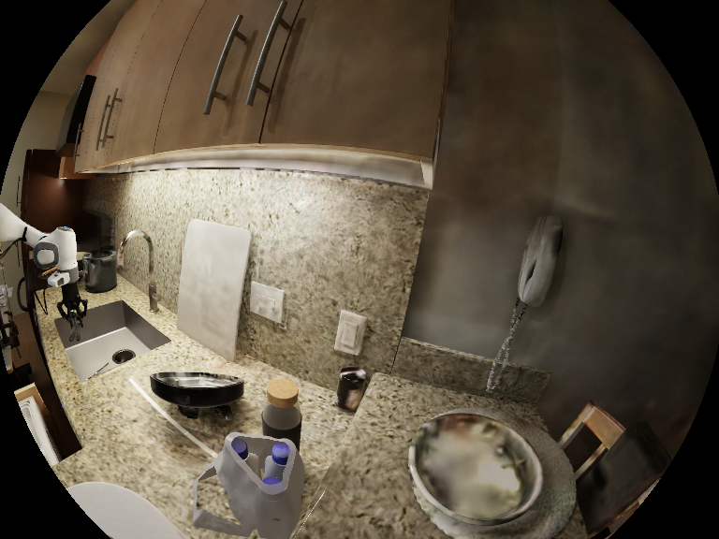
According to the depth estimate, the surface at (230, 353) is seventy centimetres from the camera.
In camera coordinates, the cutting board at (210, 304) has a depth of seventy-one centimetres.
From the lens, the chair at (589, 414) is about thirty-six centimetres away.
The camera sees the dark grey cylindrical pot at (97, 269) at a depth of seventy-four centimetres.
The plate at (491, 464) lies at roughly thirty-three centimetres from the camera.
